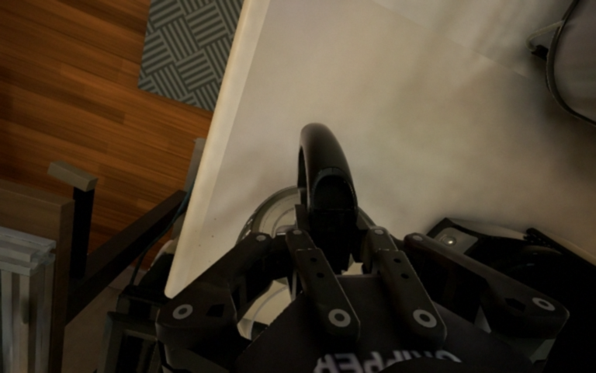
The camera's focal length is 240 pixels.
[INFO] point (502, 15) depth estimate (centimeters): 24.1
[INFO] direct distance point (27, 137)–point (206, 34) (centimeters): 99.1
[INFO] nearer item, point (206, 34) vs point (359, 137): point (359, 137)
[INFO] range offset point (212, 13) behind point (463, 145) (centimeters): 71.4
[INFO] point (27, 137) depth (from camera) (centimeters): 113.0
[INFO] sensor-to-point (64, 302) distance (centimeters): 41.8
